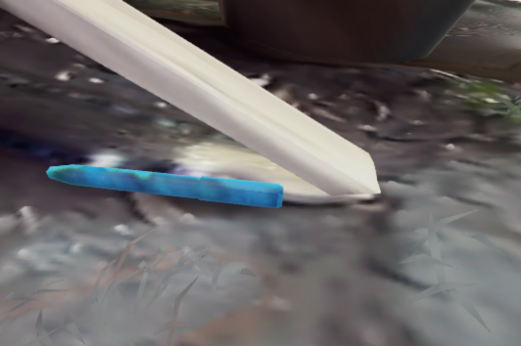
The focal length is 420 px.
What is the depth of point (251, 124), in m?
0.20
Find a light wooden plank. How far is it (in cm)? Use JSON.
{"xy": [218, 103], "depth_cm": 19.8}
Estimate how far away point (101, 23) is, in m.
0.18
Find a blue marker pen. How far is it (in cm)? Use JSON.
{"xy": [264, 190], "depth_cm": 20.7}
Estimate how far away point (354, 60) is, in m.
0.40
